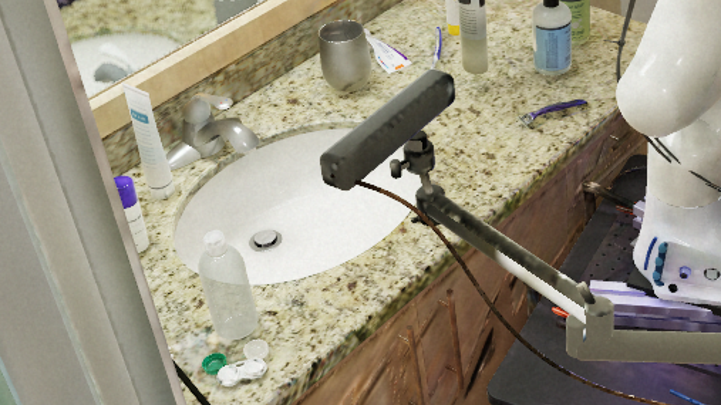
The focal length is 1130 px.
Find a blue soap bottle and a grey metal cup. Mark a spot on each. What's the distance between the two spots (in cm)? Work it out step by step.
Blue soap bottle: pixel (558, 24), depth: about 191.4 cm
Grey metal cup: pixel (347, 51), depth: about 190.8 cm
Offset in the image plane: about 36.0 cm
Depth offset = 191.4 - 190.8 = 0.6 cm
Distance = sqrt(offset in the image plane^2 + depth offset^2) = sqrt(36.0^2 + 0.6^2) = 36.0 cm
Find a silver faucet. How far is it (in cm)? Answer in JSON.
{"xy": [235, 131], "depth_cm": 175.8}
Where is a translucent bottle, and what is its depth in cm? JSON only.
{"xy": [225, 286], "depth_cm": 144.0}
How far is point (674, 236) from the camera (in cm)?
156.7
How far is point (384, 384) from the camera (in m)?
1.674
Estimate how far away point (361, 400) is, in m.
1.640
